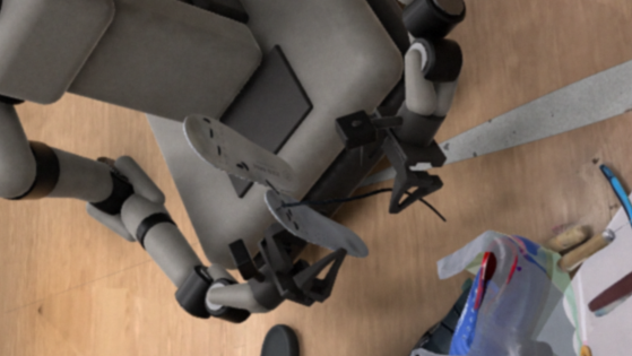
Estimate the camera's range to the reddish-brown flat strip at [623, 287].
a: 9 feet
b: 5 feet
b
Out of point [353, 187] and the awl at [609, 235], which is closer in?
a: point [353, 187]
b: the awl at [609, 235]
b
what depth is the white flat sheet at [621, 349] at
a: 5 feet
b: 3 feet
a
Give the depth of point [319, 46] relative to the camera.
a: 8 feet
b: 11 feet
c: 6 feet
c
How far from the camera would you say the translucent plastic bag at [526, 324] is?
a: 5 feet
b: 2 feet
a
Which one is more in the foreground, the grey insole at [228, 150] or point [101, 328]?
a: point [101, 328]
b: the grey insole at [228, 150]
b
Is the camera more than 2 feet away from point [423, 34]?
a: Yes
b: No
a
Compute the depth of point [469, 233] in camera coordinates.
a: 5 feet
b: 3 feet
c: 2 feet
a
